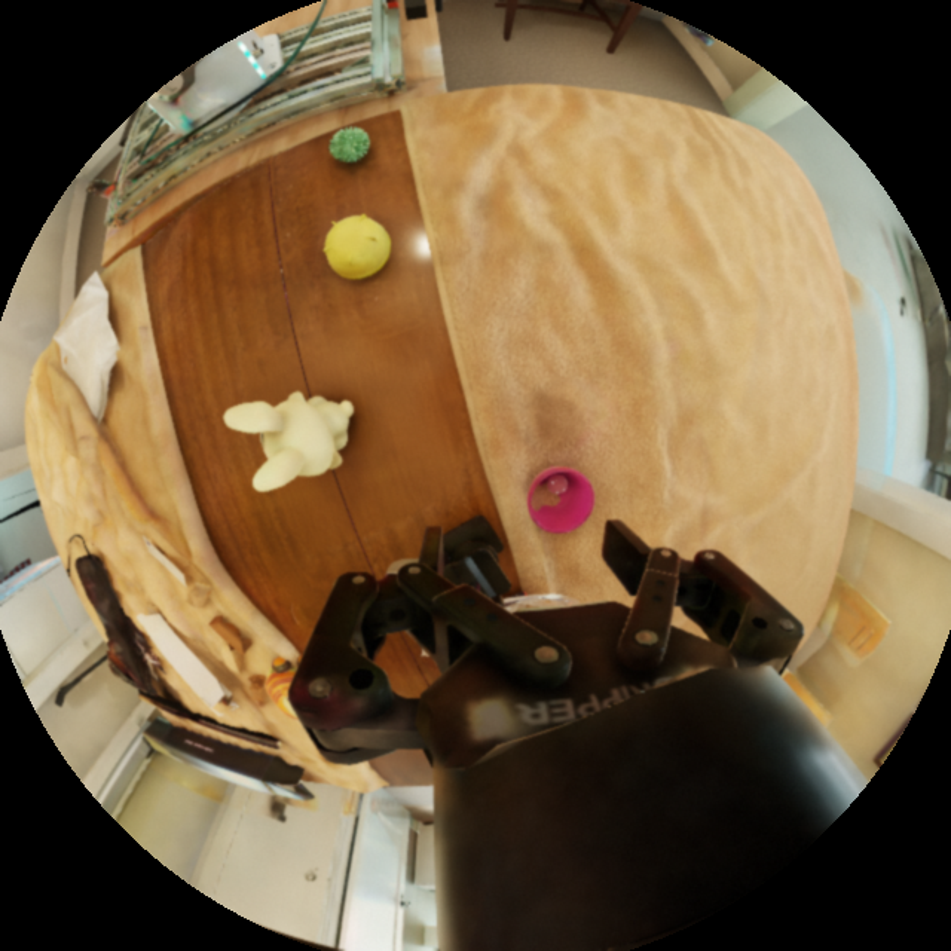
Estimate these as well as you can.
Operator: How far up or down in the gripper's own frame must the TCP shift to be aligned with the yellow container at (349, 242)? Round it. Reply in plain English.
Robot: For the arm to point straight at the yellow container at (349, 242), its up/down shift in the gripper's frame is 20 cm up.
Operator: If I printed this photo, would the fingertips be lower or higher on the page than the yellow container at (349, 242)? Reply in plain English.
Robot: In the photo, the fingertips appear lower than the yellow container at (349, 242).
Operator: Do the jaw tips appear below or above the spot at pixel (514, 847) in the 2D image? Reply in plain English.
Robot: In the 2D image, the jaw tips are above the spot at pixel (514, 847).
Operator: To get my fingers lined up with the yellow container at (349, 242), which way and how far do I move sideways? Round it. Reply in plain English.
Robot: 12 cm to the left to line up with the yellow container at (349, 242).
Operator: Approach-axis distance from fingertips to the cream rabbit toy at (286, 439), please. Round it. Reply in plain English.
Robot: Around 5 cm to go.
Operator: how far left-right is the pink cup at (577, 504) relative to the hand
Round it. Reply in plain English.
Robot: My estimate is 8 cm to the right.
